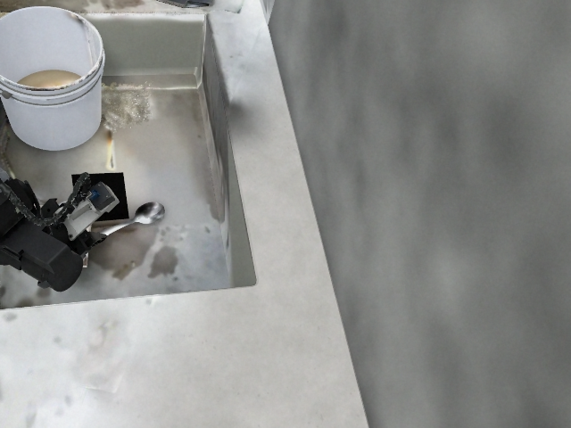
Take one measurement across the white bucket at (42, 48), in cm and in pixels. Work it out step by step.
True size ~ 24.9 cm
Opposite edges: (52, 7), (52, 150)
Size in pixels = 150 - 7 = 143 px
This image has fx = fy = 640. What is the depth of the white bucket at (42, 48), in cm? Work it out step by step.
Distance = focal length * true size / size in pixels = 640 * 24.9 / 143 = 111.4 cm
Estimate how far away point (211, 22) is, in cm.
120.0
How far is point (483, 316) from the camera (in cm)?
61.3
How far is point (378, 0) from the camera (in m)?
0.784
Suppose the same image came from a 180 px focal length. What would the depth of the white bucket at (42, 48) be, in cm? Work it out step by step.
Distance = focal length * true size / size in pixels = 180 * 24.9 / 143 = 31.3 cm
